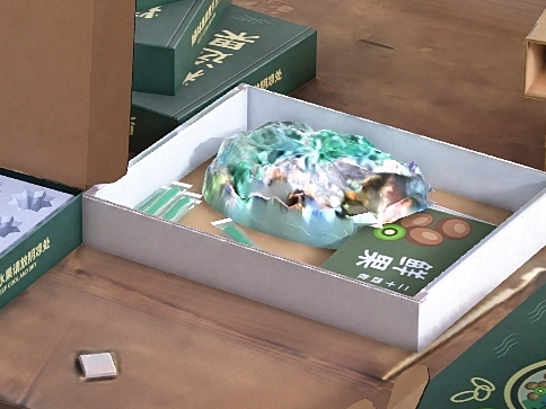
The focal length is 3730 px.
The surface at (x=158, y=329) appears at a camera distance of 4.17 m.
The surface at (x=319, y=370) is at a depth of 4.10 m.
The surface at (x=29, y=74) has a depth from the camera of 4.30 m.
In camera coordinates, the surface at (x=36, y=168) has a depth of 4.34 m.
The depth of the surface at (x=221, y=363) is 4.11 m.
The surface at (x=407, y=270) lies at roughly 4.24 m from the camera.
